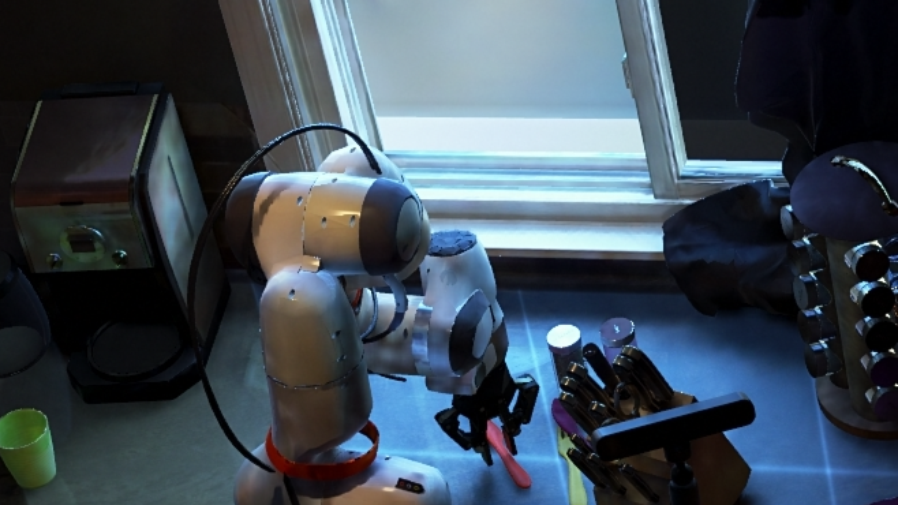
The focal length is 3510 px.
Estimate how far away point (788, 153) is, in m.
4.415
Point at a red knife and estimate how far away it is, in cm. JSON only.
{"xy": [500, 448], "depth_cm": 444.7}
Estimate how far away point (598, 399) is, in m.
4.115
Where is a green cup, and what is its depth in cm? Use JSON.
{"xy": [19, 429], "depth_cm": 458.7}
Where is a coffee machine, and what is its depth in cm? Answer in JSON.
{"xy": [123, 325], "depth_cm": 472.4}
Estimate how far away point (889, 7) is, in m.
4.138
